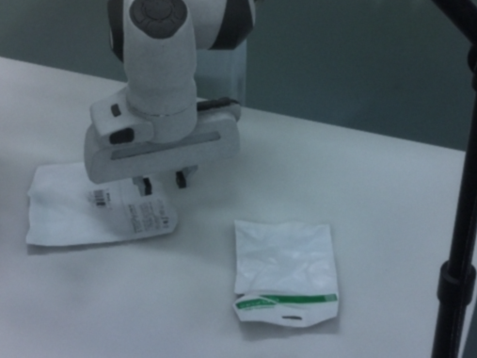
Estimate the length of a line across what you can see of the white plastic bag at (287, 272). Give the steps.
True size: about 12.5 cm
Edge pixels: (237, 271), (336, 274)
Size in the image = sqrt((336 - 237)^2 + (274 - 271)^2) = 99 px
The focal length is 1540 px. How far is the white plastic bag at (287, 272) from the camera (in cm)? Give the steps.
Depth = focal length * true size / size in the image = 1540 * 12.5 / 99 = 194.4 cm
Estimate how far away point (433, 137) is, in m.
3.26
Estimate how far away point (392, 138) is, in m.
2.13
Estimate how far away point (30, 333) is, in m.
1.87
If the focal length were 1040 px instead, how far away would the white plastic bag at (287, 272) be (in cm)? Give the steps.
Depth = focal length * true size / size in the image = 1040 * 12.5 / 99 = 131.3 cm
